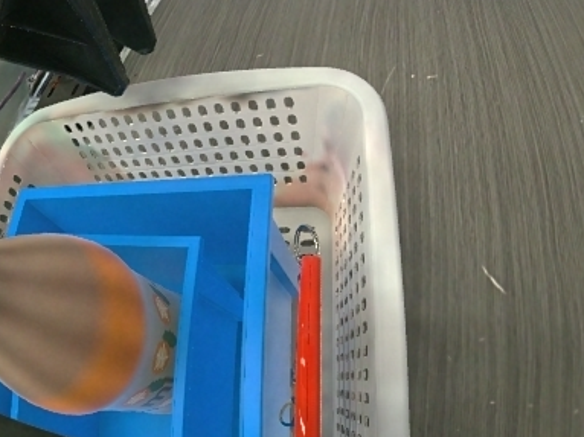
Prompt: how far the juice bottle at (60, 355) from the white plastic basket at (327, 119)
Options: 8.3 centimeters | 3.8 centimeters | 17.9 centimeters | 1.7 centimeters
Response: 17.9 centimeters

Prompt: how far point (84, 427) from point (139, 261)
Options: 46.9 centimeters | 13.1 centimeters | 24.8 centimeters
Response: 13.1 centimeters

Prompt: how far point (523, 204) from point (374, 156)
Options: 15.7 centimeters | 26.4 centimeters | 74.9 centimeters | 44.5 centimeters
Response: 15.7 centimeters

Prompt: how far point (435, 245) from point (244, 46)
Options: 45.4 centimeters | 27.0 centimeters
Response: 27.0 centimeters

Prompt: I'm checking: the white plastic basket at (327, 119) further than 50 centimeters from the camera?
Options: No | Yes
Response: No

